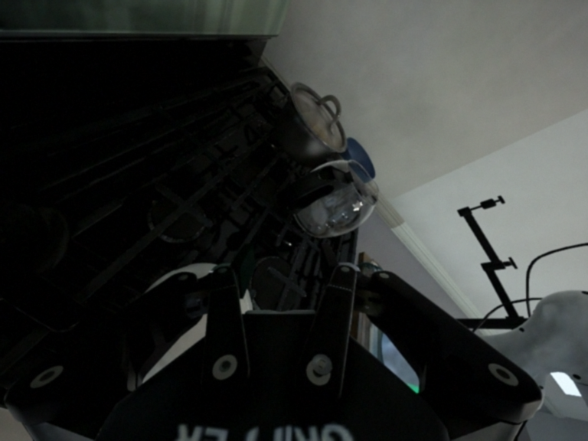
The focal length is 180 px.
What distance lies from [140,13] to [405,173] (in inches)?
32.74

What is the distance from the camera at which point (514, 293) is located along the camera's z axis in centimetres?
97.6

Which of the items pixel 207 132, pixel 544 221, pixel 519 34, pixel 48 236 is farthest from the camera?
pixel 544 221

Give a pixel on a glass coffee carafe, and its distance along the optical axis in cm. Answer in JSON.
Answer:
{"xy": [320, 194], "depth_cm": 32.0}

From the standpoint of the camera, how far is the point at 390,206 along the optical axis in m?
0.86

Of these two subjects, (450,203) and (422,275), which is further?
(422,275)

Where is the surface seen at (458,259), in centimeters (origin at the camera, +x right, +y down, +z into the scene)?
(85.8, 20.1, 94.4)

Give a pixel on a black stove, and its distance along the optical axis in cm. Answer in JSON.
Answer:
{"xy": [86, 124], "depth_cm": 21.8}

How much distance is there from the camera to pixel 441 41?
1.602 feet

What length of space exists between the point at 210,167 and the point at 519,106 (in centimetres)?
86.0

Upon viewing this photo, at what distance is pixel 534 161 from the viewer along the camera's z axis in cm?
58.9

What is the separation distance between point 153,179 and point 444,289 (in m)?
1.49

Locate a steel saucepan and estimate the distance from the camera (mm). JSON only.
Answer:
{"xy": [285, 129], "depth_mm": 420}

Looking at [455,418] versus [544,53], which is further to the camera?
[544,53]

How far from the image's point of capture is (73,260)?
202mm

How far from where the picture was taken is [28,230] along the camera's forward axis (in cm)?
16.0

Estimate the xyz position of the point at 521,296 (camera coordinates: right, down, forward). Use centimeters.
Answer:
(122.3, 40.9, 97.4)

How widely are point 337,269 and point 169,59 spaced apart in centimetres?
43.5

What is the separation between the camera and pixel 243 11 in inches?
13.58

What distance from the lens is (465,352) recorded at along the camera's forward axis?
0.06 meters
